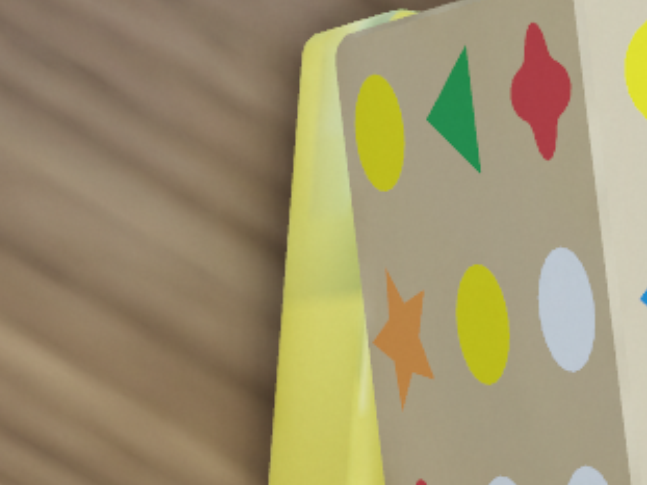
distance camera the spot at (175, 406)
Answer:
~23.8 in
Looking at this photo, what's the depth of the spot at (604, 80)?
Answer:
~21.1 in
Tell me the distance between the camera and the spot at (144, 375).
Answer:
~23.8 in
